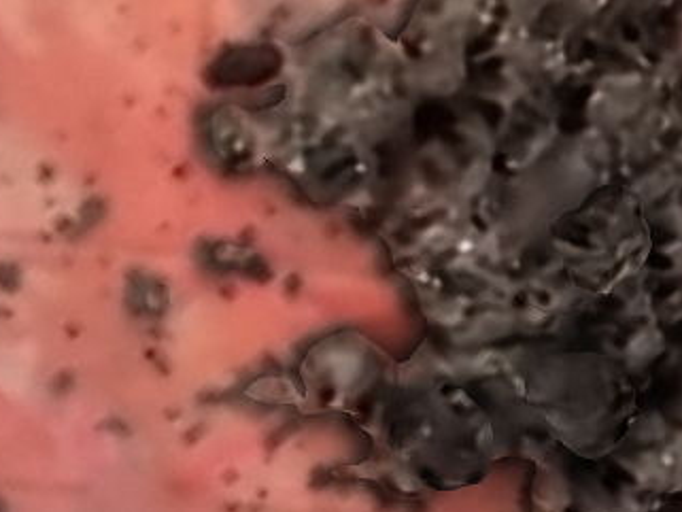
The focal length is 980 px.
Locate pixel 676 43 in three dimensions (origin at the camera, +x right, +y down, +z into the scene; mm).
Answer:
(59, -37, 165)

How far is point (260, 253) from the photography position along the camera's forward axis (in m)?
0.189

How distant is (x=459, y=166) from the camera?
0.171m

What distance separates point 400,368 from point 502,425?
2.2 centimetres

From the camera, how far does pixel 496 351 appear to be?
0.178 meters

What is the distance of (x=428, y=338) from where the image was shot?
0.613 ft

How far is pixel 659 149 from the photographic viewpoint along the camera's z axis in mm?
168

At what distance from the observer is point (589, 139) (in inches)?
6.61

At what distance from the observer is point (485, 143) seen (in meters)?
0.170

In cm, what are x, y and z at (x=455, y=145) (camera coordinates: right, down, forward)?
(2.0, -2.0, 17.2)

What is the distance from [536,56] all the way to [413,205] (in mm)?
34

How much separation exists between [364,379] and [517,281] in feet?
0.112

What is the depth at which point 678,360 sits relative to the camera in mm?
175

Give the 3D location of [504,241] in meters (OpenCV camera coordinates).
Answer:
(0.029, -0.003, 0.174)

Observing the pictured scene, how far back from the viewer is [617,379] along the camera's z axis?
6.72 inches
